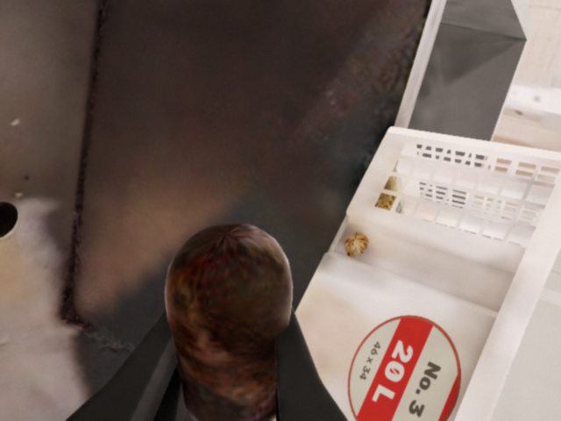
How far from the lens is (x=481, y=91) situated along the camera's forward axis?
137.0 centimetres

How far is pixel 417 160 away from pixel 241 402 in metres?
0.356

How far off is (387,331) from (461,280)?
0.071 m

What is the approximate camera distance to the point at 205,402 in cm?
11.3

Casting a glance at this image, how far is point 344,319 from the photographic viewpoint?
403 mm

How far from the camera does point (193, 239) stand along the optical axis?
0.104 meters

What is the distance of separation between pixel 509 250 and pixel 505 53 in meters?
1.131

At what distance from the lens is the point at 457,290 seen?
0.391m

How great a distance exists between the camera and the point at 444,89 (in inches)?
55.61

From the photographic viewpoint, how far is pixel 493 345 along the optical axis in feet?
1.132

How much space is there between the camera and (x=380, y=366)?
37.7cm

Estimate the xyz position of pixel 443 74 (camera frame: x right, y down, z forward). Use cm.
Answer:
(45.8, -38.2, 140.6)

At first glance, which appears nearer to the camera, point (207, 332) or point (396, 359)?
point (207, 332)

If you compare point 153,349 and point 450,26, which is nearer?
point 153,349

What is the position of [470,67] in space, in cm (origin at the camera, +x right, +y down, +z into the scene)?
(51.9, -38.9, 137.2)

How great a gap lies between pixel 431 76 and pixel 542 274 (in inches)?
46.27

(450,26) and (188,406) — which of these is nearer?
(188,406)
